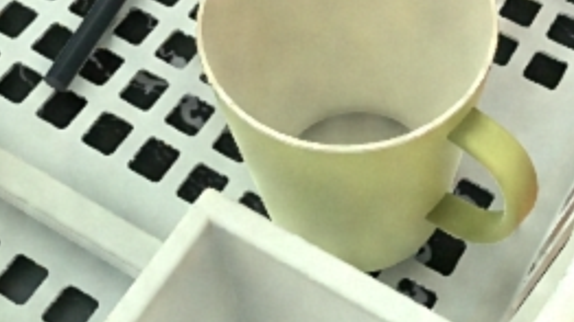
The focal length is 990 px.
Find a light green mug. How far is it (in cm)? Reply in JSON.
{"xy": [356, 134], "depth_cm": 37.8}
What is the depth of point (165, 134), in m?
0.379
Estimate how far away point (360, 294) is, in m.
0.249
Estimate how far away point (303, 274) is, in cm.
25.3
